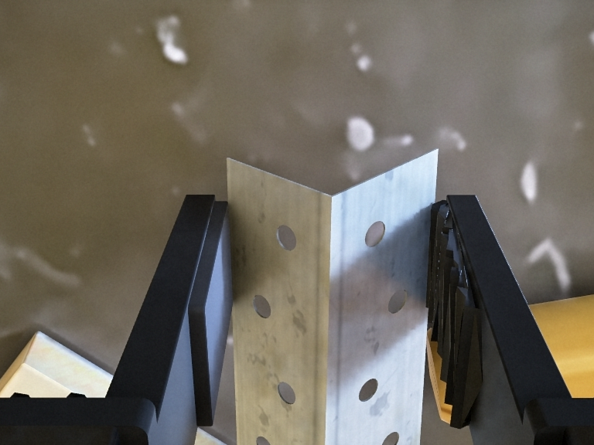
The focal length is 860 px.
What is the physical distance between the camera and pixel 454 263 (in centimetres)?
16.5

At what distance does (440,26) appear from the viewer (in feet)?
0.694

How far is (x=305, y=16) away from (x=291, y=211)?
5.8 cm

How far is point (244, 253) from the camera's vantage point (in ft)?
0.635

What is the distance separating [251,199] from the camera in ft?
0.609

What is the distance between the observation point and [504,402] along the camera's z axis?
132mm

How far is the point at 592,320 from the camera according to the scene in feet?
0.731

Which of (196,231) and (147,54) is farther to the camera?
(147,54)

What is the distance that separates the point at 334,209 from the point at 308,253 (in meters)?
0.013

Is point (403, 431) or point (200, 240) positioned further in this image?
point (403, 431)

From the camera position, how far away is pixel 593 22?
0.692 ft

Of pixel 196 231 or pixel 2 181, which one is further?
pixel 2 181

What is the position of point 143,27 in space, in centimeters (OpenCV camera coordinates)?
(-3.8, -4.8, 21.1)

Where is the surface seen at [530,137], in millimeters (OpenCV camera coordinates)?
(61, -22, 224)

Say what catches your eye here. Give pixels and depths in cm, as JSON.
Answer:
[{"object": "metal angle bracket", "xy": [306, 342], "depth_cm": 18.8}]

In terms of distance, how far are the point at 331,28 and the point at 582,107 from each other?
0.068 meters

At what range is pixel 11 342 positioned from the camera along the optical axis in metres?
0.250

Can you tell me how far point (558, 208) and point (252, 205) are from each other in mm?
93
